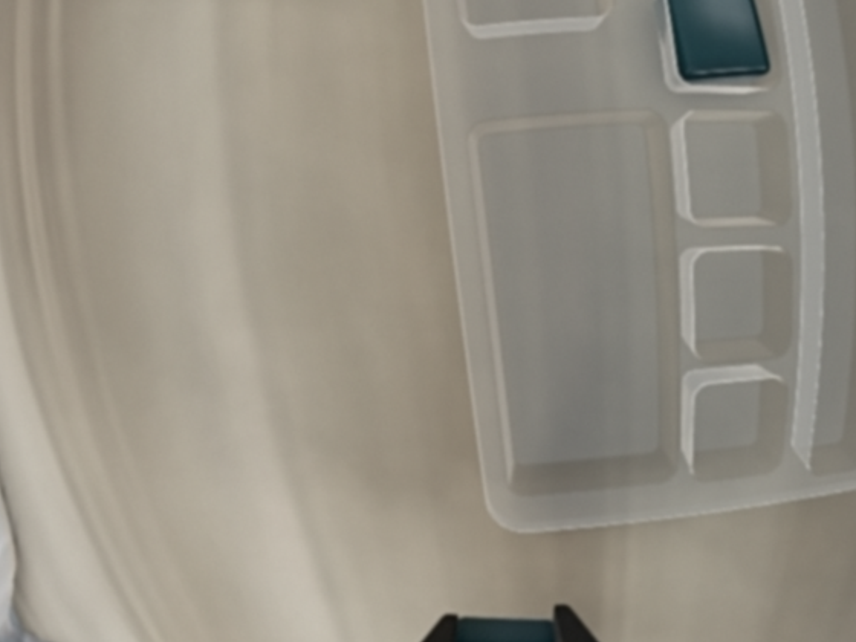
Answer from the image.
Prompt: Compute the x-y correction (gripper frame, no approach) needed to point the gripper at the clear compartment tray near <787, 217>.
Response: right: 56 mm, up: 83 mm

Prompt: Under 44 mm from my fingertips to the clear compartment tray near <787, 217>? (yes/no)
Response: no

